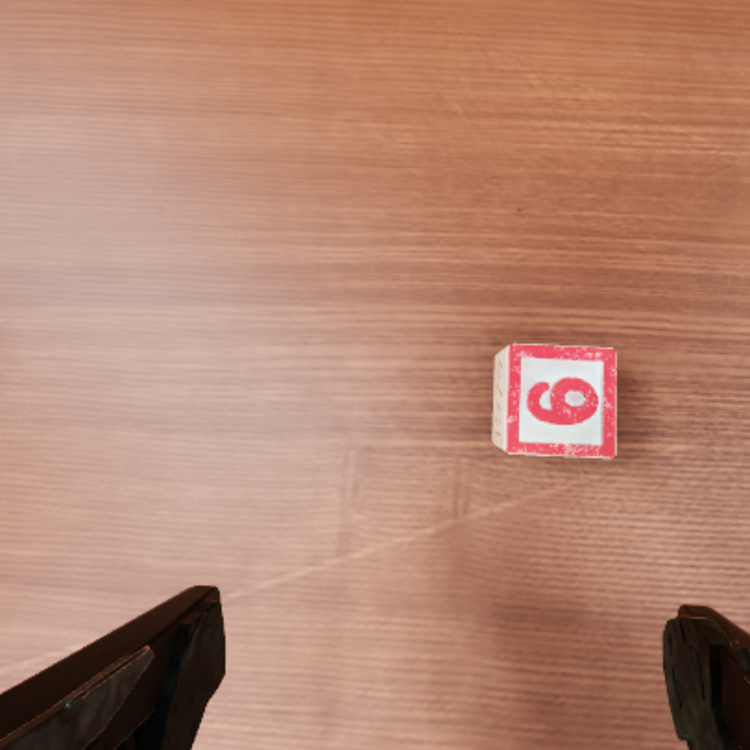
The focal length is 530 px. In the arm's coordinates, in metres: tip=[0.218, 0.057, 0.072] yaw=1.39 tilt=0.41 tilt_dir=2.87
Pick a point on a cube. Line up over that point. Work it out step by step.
Cube: at (562, 412)
Spot straight below the gripper: (436, 517)
Error right in the image: about 0.032 m
Error up in the image: about 0.034 m
Image right, in the arm's axes = (cos(yaw), sin(yaw)) = (cos(1.39), sin(1.39)) = (0.180, 0.984)
Image up, in the arm's axes = (-sin(yaw), cos(yaw)) = (-0.984, 0.180)
Move = error right * image right + error up * image up = 0.032 * (0.180, 0.984) + 0.034 * (-0.984, 0.180) = (-0.028, 0.038) m
Target = tip + move = (0.218, 0.057) + (-0.028, 0.038) = (0.190, 0.095) m
Length of the move = sqrt((-0.028)^2 + 0.038^2) = 0.047 m
Lined up before moving (within 0.02 m)? 0.047 >= 0.02, so no
